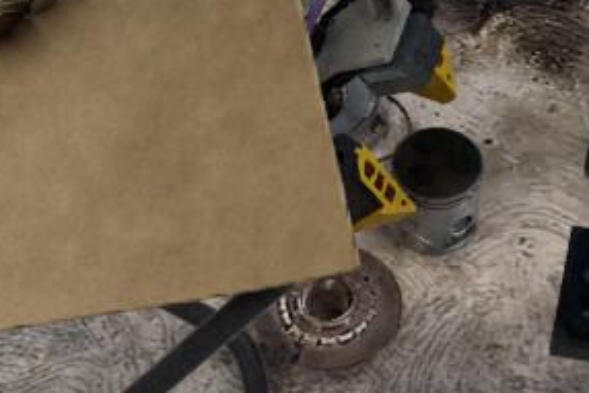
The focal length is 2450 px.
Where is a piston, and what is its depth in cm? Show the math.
Location: (439, 212)
Opposite edges: (434, 256), (438, 127)
Span in the image = sqrt((438 - 434)^2 + (256 - 127)^2) = 129 px
Physical span: about 8.2 cm
Depth = focal length * physical span / span in the image = 2450 * 8.2 / 129 = 155.7 cm
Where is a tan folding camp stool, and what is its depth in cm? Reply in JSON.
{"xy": [192, 157], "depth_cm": 125.0}
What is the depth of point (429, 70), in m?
1.414
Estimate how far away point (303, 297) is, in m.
1.510
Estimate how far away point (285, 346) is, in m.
1.494
